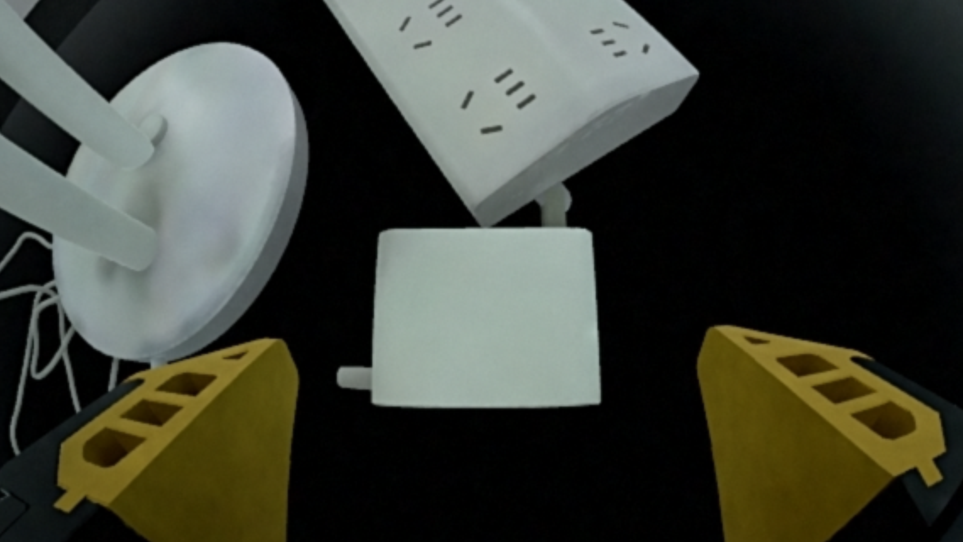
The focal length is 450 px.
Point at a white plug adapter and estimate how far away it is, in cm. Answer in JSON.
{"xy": [542, 337], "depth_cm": 12.0}
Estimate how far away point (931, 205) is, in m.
0.175
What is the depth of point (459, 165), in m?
0.138
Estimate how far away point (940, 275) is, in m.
0.163
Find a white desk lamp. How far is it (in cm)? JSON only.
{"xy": [165, 231], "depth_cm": 14.0}
